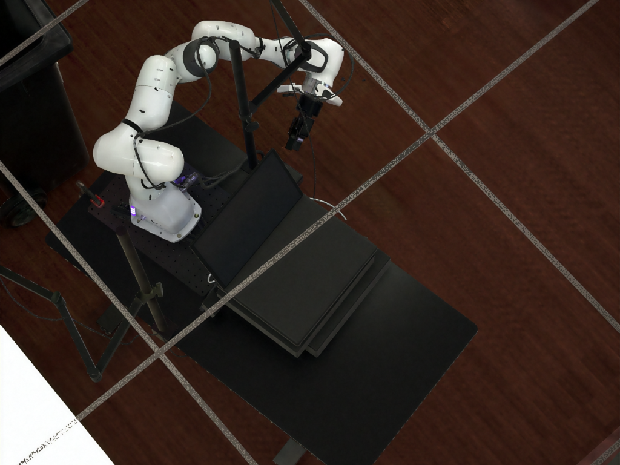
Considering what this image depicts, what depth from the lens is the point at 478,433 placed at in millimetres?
5189

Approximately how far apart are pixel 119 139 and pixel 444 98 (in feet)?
5.693

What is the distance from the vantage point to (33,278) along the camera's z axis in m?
5.418

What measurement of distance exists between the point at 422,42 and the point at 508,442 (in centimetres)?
153.2

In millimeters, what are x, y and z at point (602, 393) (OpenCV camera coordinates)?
(1001, 551, 5226)

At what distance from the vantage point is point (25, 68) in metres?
4.592

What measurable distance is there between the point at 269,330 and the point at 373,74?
5.764 feet

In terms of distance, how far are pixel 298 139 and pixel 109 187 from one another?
1.956 ft

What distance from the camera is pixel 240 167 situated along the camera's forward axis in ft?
15.244

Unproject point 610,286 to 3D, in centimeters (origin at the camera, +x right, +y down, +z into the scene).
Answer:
(105.6, 18.8, 535.4)

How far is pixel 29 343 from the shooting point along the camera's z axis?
5.337 metres

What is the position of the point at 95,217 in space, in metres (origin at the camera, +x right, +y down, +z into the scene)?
(-0.650, -0.045, 4.620)

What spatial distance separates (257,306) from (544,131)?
1682 mm

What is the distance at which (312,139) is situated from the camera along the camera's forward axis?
5570 millimetres

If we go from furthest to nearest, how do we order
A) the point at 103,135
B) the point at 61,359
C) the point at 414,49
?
the point at 414,49 > the point at 61,359 > the point at 103,135

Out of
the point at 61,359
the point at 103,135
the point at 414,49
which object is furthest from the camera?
the point at 414,49

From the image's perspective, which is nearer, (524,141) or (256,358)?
(256,358)

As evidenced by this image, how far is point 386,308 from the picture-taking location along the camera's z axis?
450.5cm

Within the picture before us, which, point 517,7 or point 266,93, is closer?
point 266,93

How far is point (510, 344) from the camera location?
529.2 centimetres

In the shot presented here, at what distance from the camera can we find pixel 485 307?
17.517ft

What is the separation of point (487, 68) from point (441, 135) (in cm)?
32.0

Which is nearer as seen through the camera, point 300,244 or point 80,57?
point 300,244
